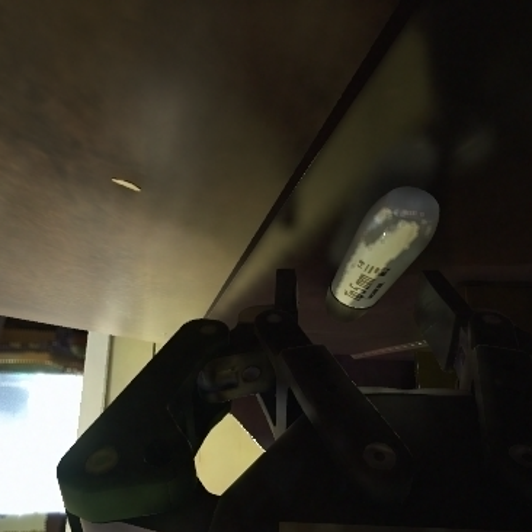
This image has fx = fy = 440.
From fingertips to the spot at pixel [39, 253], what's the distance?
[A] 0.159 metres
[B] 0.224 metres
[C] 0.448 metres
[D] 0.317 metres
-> [A]
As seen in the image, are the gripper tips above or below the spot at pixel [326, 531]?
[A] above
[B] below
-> [A]
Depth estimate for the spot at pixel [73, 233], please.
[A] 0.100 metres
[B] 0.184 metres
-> [B]
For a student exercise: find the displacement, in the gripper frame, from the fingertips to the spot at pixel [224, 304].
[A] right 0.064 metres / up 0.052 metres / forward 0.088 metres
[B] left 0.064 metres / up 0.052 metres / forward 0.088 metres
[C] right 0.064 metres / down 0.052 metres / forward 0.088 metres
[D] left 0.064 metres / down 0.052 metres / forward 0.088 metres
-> [D]
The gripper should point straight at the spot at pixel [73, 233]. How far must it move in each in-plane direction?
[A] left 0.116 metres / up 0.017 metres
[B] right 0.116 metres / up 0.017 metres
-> [A]
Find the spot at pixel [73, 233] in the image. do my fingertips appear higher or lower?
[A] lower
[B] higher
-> [A]
